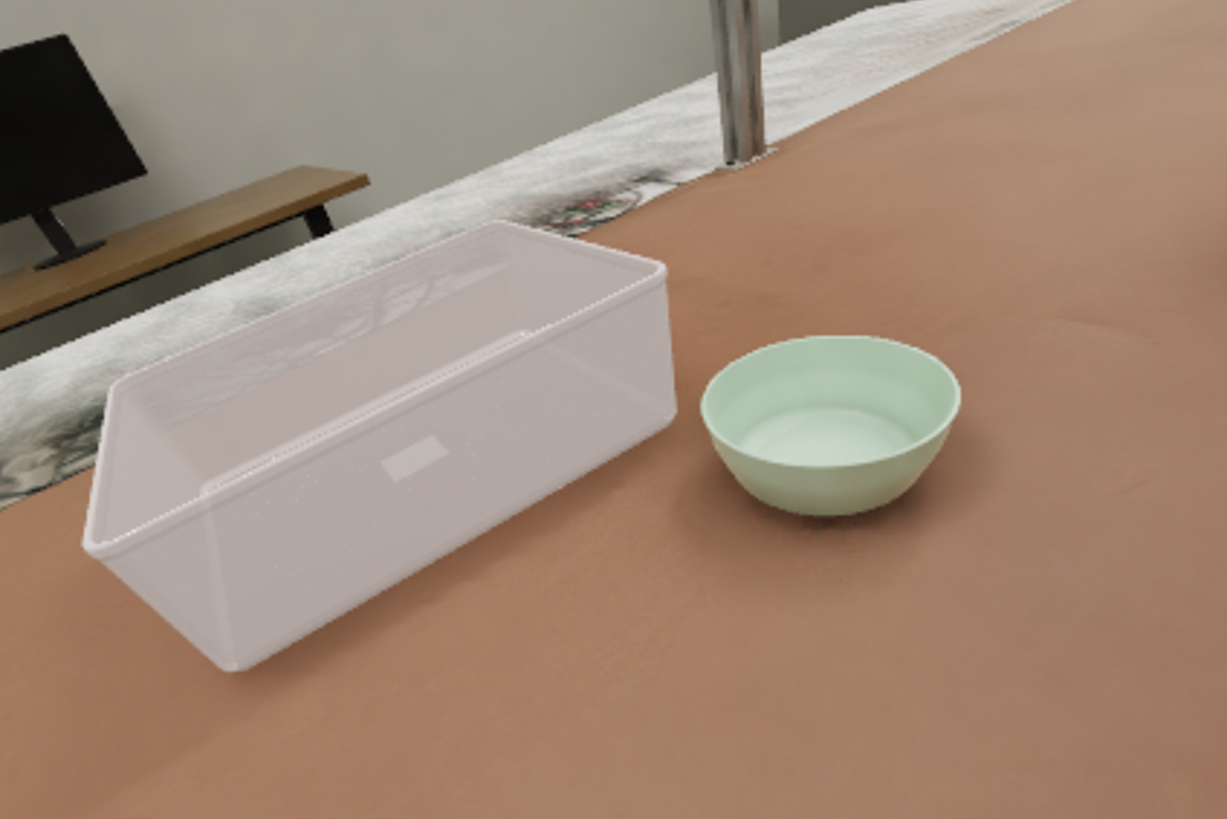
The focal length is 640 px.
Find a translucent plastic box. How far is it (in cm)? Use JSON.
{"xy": [212, 499], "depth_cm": 28.2}
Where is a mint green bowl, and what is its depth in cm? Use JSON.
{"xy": [858, 397], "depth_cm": 36.8}
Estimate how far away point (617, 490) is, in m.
0.381
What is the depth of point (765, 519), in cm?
33.2
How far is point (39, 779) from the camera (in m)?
0.318
